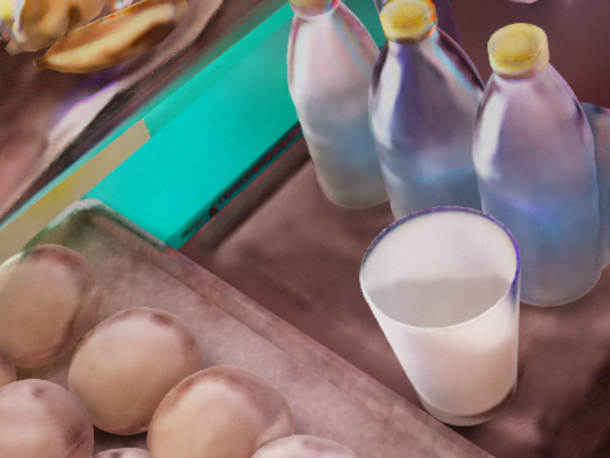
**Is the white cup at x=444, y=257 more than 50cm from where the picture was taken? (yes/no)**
Yes.

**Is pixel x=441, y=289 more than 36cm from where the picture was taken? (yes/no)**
Yes.

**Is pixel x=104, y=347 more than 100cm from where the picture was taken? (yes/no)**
No.

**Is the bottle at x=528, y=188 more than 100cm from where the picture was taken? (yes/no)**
No.

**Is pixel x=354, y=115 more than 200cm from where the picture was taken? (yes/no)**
No.

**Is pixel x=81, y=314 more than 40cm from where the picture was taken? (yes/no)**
Yes.

